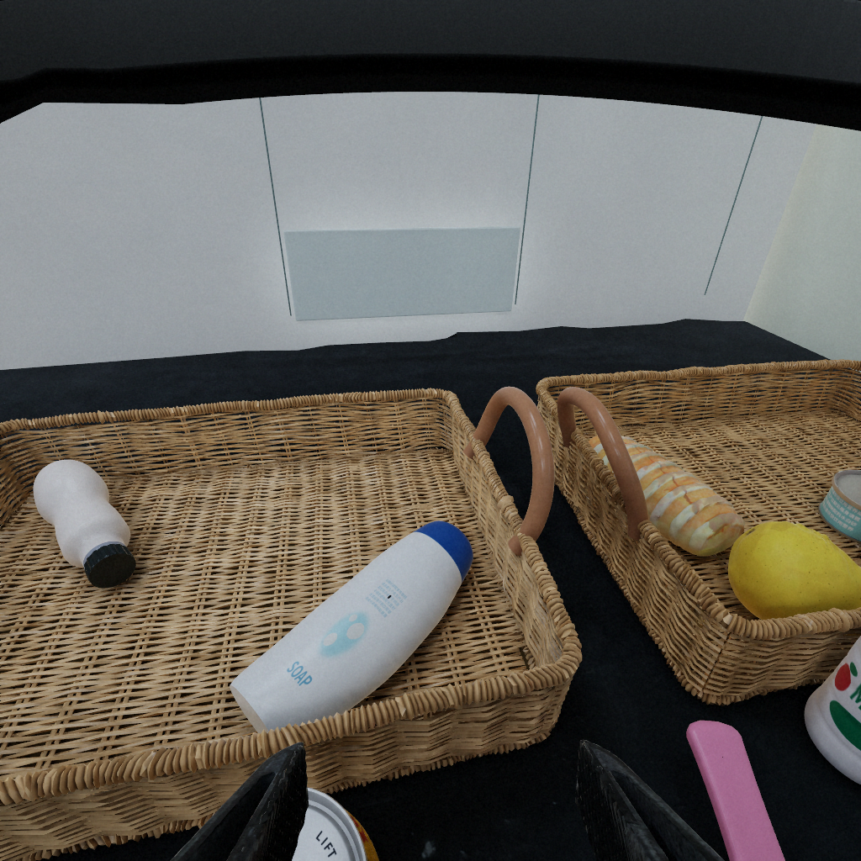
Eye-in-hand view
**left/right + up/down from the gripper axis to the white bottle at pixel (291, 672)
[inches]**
left by 2.8; down by 1.5

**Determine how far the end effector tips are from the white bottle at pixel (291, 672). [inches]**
6.3

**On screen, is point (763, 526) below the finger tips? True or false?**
False

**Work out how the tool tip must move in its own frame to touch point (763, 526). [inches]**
right by 8.1; up by 0.9; forward by 7.8

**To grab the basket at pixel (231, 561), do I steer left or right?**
left

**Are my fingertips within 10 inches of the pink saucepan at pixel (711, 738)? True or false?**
True

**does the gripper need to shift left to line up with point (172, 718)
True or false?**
True

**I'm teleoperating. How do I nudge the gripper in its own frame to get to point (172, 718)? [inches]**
left by 5.4; down by 2.8; forward by 6.1

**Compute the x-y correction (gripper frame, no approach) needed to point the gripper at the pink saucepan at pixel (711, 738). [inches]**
right by 4.5; down by 2.0

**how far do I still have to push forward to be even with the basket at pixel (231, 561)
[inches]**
9.7

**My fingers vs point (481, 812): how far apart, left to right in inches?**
right by 0.8

